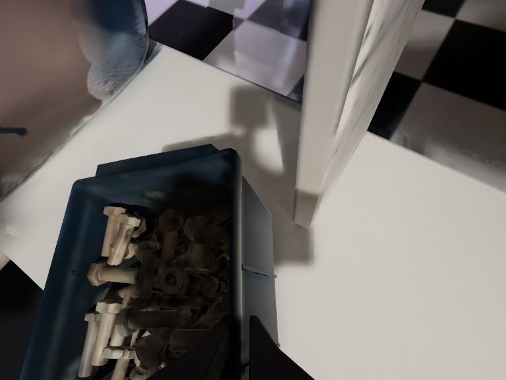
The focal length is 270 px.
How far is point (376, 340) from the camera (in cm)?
19.1
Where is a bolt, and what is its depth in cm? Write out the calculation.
Location: (147, 287)
Edge pixels: (148, 241), (148, 300)
Span in pixels = 300 - 241 = 59 px
Real span: about 3.1 cm
Distance = focal length * real span / span in pixels = 270 * 3.1 / 59 = 14.2 cm
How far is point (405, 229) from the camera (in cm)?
22.2
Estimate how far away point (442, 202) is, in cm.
22.8
